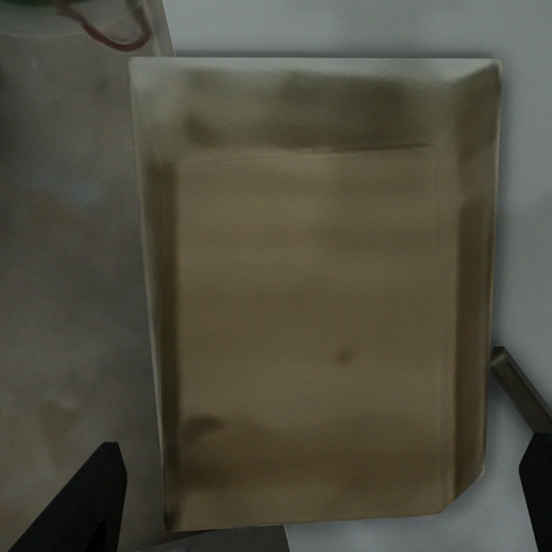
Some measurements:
Q1. The point at <438, 310> is how far from the camera?
(a) 78 mm
(b) 121 mm
(c) 188 mm
(d) 50 mm
A1. b

Q2. Estimate how far the point at <438, 310> lies from the point at <486, 345> in the physical scene.
(a) 21 mm
(b) 11 mm
A2. a

Q3. Could you work out the distance between the point at <428, 205> and the point at <280, 376>?
(a) 105 mm
(b) 53 mm
(c) 14 mm
(d) 27 mm
A3. b

Q4. Where along the depth axis is the point at <486, 345>, counting from the camera?
(a) 61 mm
(b) 283 mm
(c) 29 mm
(d) 132 mm
A4. d

